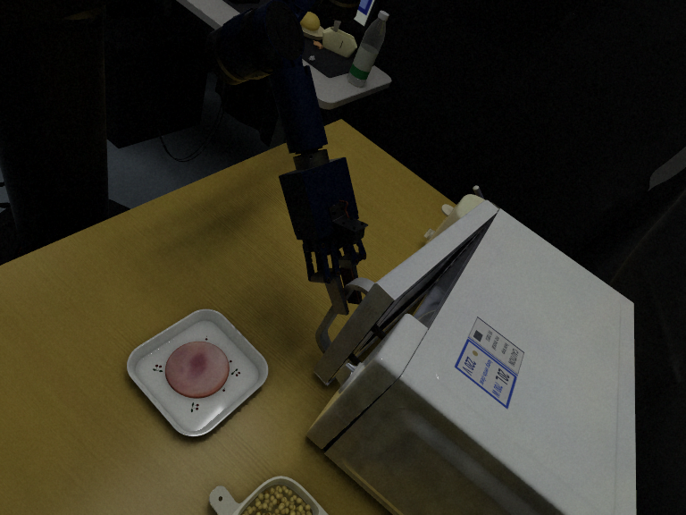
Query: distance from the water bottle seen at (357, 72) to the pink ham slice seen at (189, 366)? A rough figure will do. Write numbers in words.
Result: one hundred four centimetres
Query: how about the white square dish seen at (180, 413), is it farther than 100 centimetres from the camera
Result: nope
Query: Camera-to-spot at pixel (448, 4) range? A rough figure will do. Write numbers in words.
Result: one hundred thirty-four centimetres
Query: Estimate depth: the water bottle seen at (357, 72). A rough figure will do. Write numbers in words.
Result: one hundred twenty-five centimetres
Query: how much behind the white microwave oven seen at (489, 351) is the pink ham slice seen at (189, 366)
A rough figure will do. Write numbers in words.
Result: eleven centimetres
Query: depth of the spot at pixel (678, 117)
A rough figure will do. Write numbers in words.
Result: one hundred centimetres
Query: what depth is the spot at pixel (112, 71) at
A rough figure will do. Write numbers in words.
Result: one hundred fifty-two centimetres
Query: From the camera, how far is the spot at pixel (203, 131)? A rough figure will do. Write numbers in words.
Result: two hundred five centimetres
